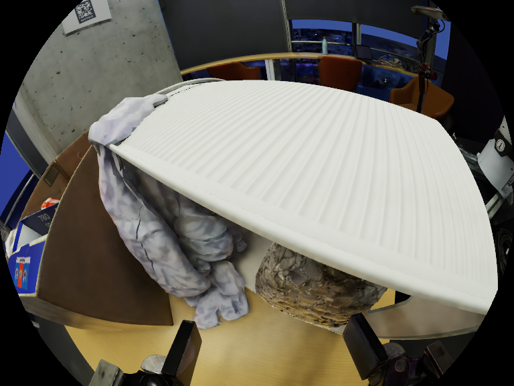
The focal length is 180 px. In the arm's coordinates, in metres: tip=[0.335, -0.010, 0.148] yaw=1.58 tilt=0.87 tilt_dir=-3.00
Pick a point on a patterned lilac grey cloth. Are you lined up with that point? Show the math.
Patterned lilac grey cloth: pixel (137, 201)
Going straight down, the gripper lands at: (282, 315)
Error right in the image ≈ -0.153 m
Error up in the image ≈ 0.106 m
Image right, in the arm's axes = (cos(yaw), sin(yaw)) = (cos(1.58), sin(1.58)) = (-0.009, 1.000)
Image up, in the arm's axes = (-sin(yaw), cos(yaw)) = (-1.000, -0.009)
Move = error right × image right + error up × image up = -0.153 × (-0.009, 1.000) + 0.106 × (-1.000, -0.009) = (-0.105, -0.154) m
Goal = tip + move = (0.335, -0.010) + (-0.105, -0.154) = (0.230, -0.164) m
Distance to move = √((-0.105)² + (-0.154)²) = 0.186 m
Lined up (within 0.02 m)? 0.186 ≥ 0.02, so no
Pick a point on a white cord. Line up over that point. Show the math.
White cord: pixel (178, 86)
Going straight down, the gripper lands at: (282, 315)
Error right in the image ≈ -0.105 m
Error up in the image ≈ 0.233 m
Image right, in the arm's axes = (cos(yaw), sin(yaw)) = (cos(1.58), sin(1.58)) = (-0.009, 1.000)
Image up, in the arm's axes = (-sin(yaw), cos(yaw)) = (-1.000, -0.009)
Move = error right × image right + error up × image up = -0.105 × (-0.009, 1.000) + 0.233 × (-1.000, -0.009) = (-0.232, -0.107) m
Goal = tip + move = (0.335, -0.010) + (-0.232, -0.107) = (0.103, -0.117) m
Distance to move = √((-0.232)² + (-0.107)²) = 0.255 m
Already lined up (within 0.02 m)? 0.255 ≥ 0.02, so no
